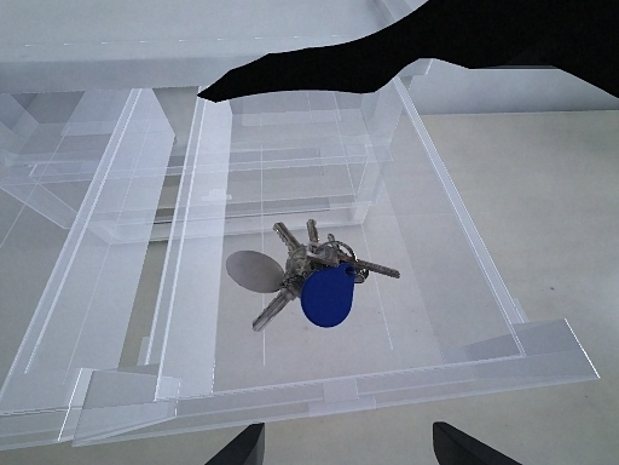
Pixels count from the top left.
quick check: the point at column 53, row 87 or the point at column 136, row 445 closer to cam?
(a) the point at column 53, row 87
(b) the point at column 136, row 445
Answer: (a) the point at column 53, row 87
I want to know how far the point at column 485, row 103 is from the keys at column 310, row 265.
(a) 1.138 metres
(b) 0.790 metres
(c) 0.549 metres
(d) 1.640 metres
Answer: (c) 0.549 metres
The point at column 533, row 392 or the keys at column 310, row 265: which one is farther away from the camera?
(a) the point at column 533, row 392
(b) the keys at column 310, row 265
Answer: (a) the point at column 533, row 392
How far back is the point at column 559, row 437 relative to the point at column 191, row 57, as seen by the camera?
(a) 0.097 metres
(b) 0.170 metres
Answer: (a) 0.097 metres
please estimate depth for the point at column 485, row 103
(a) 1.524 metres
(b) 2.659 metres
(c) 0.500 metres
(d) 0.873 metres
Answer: (c) 0.500 metres
